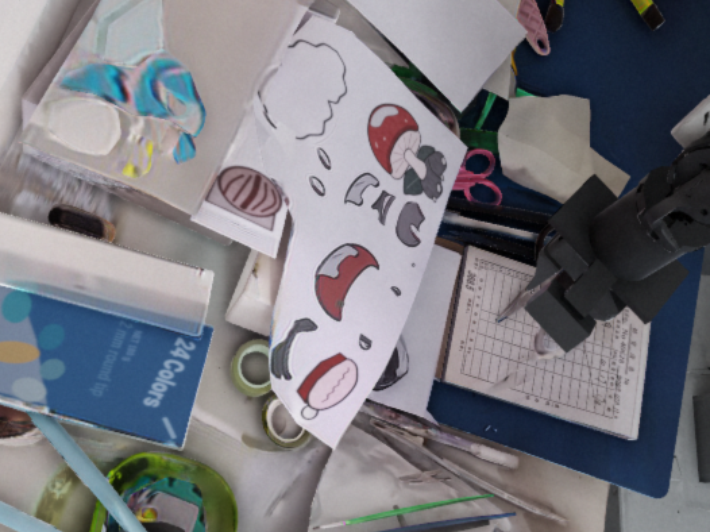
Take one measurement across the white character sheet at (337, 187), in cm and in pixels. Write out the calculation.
Physical size ≈ 27.4 cm
Edge pixels: (270, 380), (382, 62)
Size in the image = √((382 − 270)² + (380 − 62)²) = 337 px
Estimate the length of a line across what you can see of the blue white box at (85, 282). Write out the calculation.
Physical size ≈ 5.3 cm
Edge pixels: (79, 306), (98, 239)
Size in the image = √((98 − 79)² + (306 − 239)²) = 70 px
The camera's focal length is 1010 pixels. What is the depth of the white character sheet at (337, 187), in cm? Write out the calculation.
Depth = focal length × physical size / size in the image = 1010 × 27.4 / 337 = 82.1 cm
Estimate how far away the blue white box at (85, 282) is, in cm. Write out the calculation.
Depth = focal length × physical size / size in the image = 1010 × 5.3 / 70 = 76.5 cm
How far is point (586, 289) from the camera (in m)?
0.694
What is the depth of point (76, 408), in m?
0.725
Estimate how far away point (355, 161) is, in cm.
78.2
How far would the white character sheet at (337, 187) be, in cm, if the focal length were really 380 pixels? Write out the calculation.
Depth = focal length × physical size / size in the image = 380 × 27.4 / 337 = 30.9 cm
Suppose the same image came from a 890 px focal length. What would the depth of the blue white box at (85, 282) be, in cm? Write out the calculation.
Depth = focal length × physical size / size in the image = 890 × 5.3 / 70 = 67.4 cm
